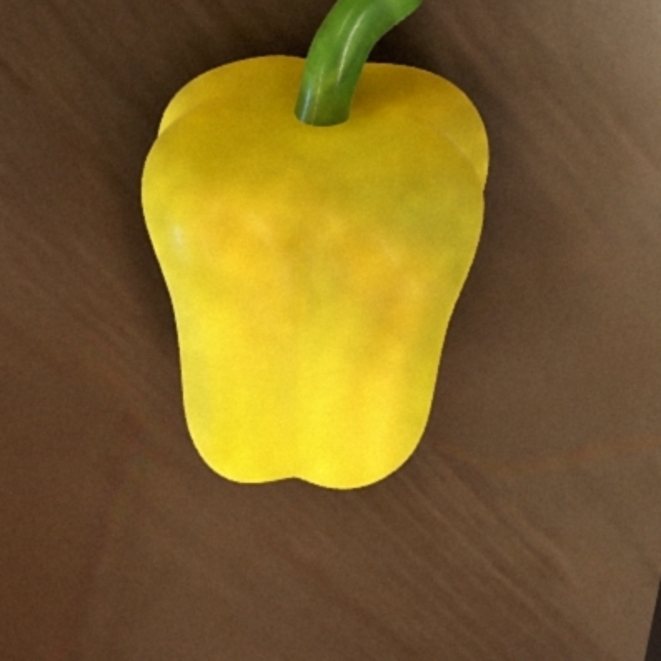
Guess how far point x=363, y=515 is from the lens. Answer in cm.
21.5cm
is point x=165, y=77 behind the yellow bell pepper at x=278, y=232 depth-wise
Yes
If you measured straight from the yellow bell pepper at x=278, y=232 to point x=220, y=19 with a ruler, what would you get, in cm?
4.6cm
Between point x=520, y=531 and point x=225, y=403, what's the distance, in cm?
8.6cm
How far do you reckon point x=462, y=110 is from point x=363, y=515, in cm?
9.0cm
